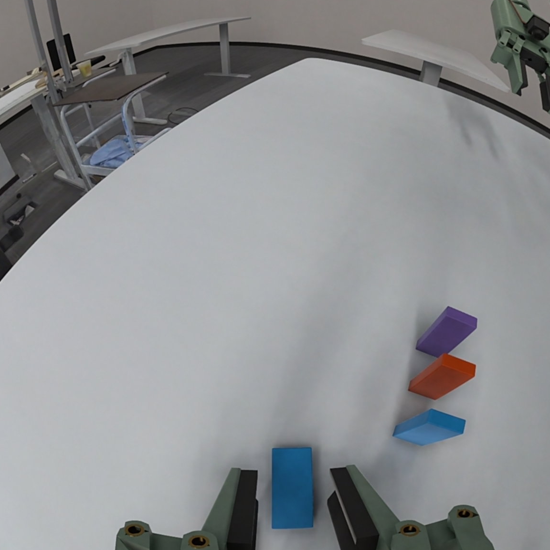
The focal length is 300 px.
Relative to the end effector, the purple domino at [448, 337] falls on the right.
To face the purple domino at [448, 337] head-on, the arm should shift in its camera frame up.
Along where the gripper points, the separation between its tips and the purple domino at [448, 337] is 32 millimetres.
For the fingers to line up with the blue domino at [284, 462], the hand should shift 4 millimetres to the left.
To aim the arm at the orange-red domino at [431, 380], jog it 75 millimetres to the right and 43 millimetres up.
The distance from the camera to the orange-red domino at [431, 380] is 138 millimetres.
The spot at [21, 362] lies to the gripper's left.
